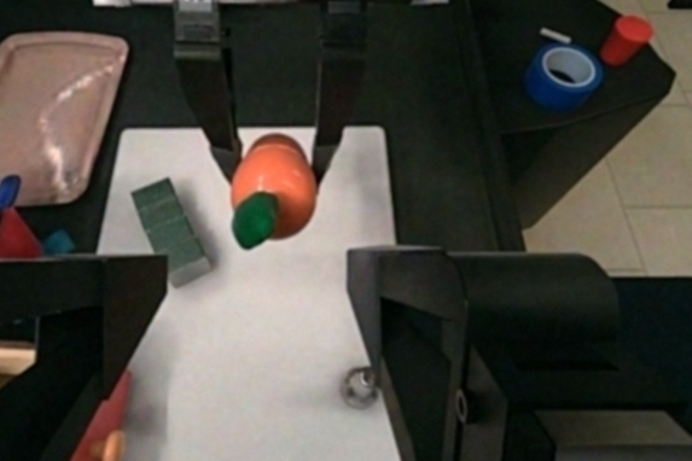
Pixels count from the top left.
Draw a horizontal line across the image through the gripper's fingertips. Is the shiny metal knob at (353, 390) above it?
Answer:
no
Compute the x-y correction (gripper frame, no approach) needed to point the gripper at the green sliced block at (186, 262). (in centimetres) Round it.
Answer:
left 8, down 10
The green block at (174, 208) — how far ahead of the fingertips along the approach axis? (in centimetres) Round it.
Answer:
27
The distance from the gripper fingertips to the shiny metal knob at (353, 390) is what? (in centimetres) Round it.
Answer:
27
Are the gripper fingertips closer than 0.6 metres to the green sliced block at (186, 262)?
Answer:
yes
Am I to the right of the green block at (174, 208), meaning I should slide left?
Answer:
yes
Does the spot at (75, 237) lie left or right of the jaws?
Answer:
left
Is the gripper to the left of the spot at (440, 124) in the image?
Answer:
yes
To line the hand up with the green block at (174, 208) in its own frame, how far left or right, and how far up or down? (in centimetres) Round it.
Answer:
left 10, down 6
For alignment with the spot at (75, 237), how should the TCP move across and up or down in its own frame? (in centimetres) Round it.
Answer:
left 20, down 10
